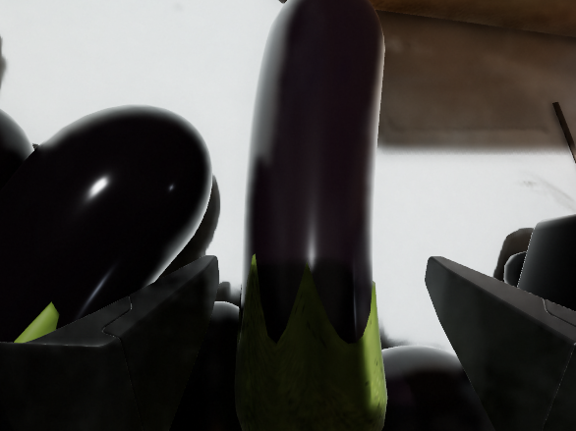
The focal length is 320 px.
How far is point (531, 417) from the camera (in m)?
0.065
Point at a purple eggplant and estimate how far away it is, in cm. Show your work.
Location: (326, 87)
Opposite edges: (244, 214), (373, 214)
Apparent size = 373 - 244 = 129 px
Actual size: about 4.9 cm
Distance = focal length * actual size / apparent size = 320 * 4.9 / 129 = 12.2 cm
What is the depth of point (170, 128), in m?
0.115
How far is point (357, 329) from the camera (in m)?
0.099
